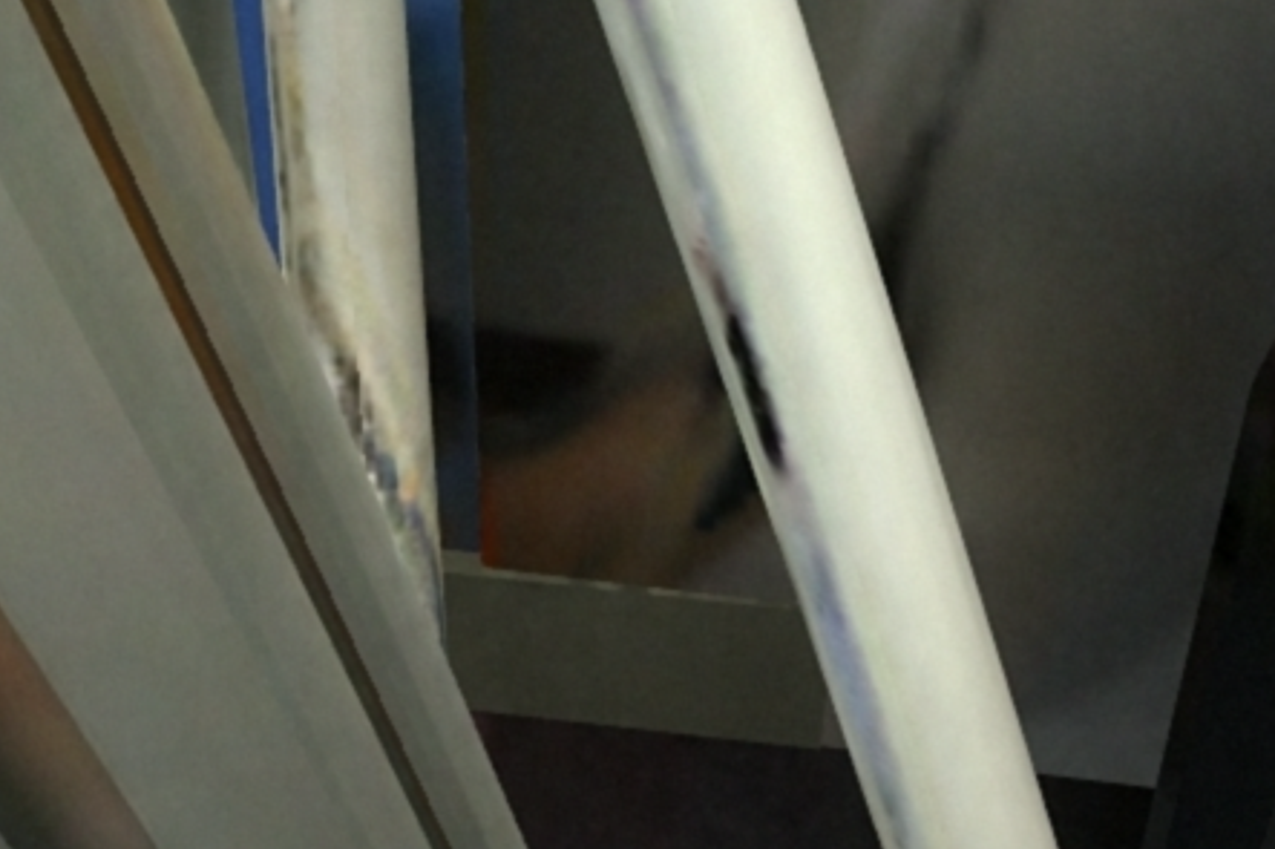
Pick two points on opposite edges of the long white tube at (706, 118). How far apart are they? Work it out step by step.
True span ≈ 3.2 cm
Edges: (642, 140), (819, 81)
Span in pixels = √((819 − 642)² + (140 − 81)²) = 187 px
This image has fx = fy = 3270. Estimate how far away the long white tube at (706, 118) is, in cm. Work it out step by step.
Depth = focal length × true span ÷ span in pixels = 3270 × 3.2 ÷ 187 = 56.0 cm
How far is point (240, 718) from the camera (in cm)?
20.8
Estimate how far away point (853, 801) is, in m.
1.285
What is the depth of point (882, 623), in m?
0.599
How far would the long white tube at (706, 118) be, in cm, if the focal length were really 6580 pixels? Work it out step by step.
Depth = focal length × true span ÷ span in pixels = 6580 × 3.2 ÷ 187 = 112.6 cm
